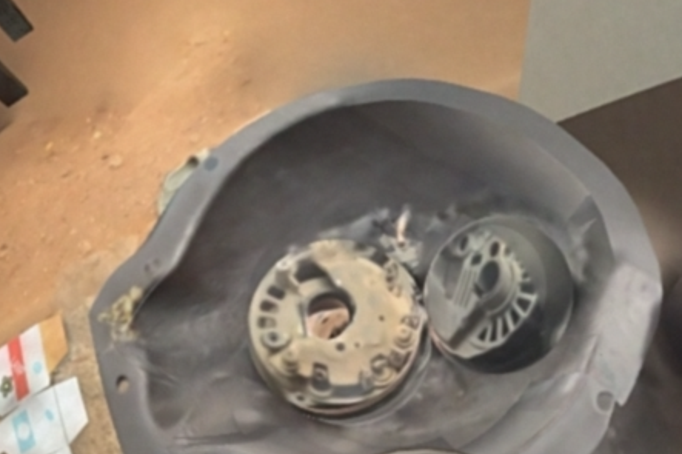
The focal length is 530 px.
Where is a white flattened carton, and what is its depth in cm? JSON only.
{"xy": [13, 373], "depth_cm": 131.3}
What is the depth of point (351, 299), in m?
0.33
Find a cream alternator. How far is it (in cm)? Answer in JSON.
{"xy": [351, 359], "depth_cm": 32.0}
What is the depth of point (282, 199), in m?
0.39
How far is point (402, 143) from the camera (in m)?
0.38
